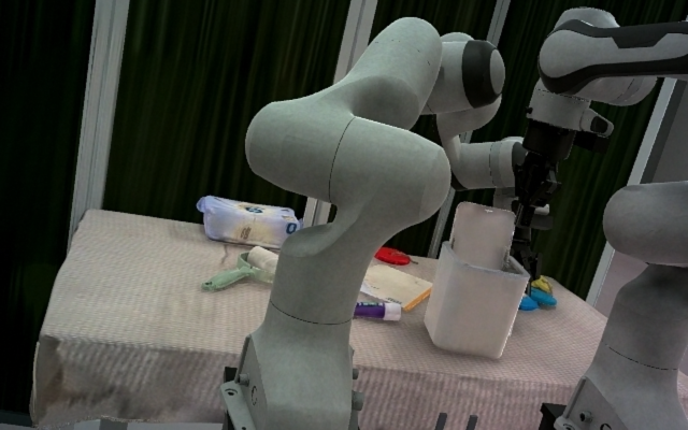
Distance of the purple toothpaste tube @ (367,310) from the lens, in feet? 4.1 feet
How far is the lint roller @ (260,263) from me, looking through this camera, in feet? 4.4 feet
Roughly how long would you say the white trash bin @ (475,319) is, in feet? 0.9 feet
